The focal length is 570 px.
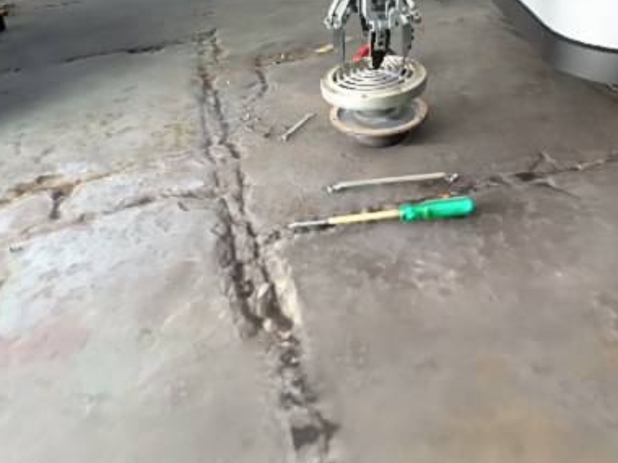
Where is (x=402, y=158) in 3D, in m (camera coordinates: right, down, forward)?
(0.130, -0.101, 0.791)

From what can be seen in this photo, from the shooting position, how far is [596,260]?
22.96 inches

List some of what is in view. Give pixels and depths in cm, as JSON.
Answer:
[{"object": "round metal grille", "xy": [353, 96], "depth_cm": 75.5}, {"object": "green handled screwdriver", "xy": [465, 205], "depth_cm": 65.0}]

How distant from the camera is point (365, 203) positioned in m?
0.71

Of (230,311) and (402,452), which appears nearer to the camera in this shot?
(402,452)

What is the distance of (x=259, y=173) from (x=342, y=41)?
0.21 m

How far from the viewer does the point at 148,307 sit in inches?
23.63

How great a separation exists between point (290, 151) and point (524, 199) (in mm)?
337

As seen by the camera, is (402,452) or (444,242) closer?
(402,452)

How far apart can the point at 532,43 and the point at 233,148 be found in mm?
489

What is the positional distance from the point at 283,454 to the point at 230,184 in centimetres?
42.3

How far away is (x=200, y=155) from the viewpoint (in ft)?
2.82

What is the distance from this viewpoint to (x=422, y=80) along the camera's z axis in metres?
0.77

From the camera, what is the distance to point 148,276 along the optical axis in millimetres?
643

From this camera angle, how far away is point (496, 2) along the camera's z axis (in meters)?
1.06

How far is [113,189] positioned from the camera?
80.8 cm

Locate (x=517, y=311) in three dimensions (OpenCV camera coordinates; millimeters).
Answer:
(200, 76, 539)

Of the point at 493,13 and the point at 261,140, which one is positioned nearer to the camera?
the point at 261,140
